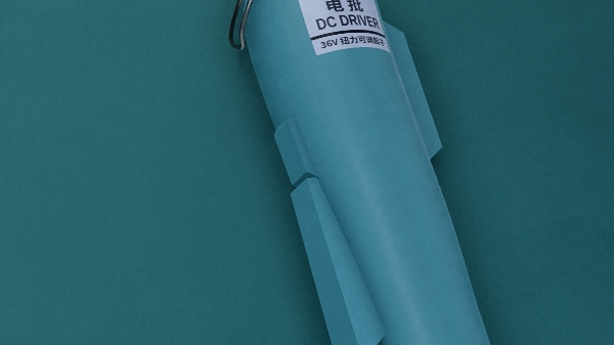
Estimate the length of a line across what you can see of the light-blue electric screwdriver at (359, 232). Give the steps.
True size ≈ 3.7 cm
Opposite edges: (306, 250), (446, 204)
Apparent size = √((446 - 306)² + (250 - 204)²) = 147 px
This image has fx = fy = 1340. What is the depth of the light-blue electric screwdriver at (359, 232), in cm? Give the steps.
Distance from the camera = focal length · true size / apparent size = 1340 · 3.7 / 147 = 33.7 cm
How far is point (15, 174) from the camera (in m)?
0.340
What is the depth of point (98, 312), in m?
0.332
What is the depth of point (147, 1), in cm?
37.0
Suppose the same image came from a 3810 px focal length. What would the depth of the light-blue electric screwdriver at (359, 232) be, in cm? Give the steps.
Distance from the camera = focal length · true size / apparent size = 3810 · 3.7 / 147 = 95.9 cm
